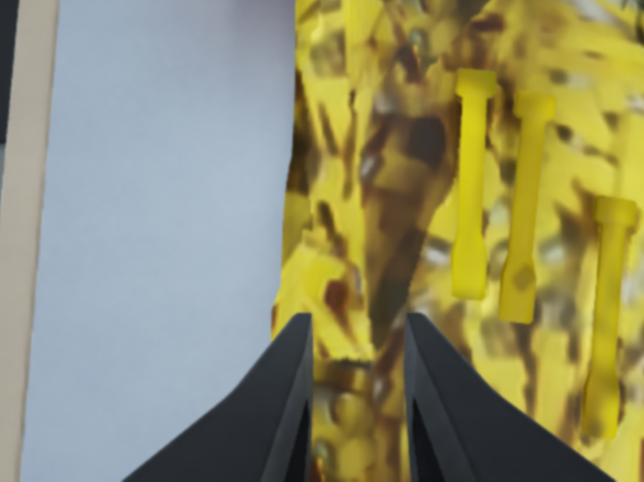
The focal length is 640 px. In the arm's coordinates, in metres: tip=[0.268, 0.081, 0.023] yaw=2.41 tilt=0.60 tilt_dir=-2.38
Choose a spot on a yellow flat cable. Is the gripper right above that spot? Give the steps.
Yellow flat cable: pixel (469, 267)
Going straight down, the gripper lands at: (347, 317)
Gap right in the image ≈ 0.030 m
Gap up in the image ≈ 0.013 m
Image right, in the arm's axes = (cos(yaw), sin(yaw)) = (cos(2.41), sin(2.41)) = (-0.744, 0.668)
Image up, in the arm's axes = (-sin(yaw), cos(yaw)) = (-0.668, -0.744)
Move = gap right × image right + gap up × image up = 0.030 × (-0.744, 0.668) + 0.013 × (-0.668, -0.744) = (-0.031, 0.010) m
Target = tip + move = (0.268, 0.081) + (-0.031, 0.010) = (0.237, 0.091) m
Distance to move = √((-0.031)² + 0.010²) = 0.033 m
Lined up (within 0.02 m)? 0.033 ≥ 0.02, so no
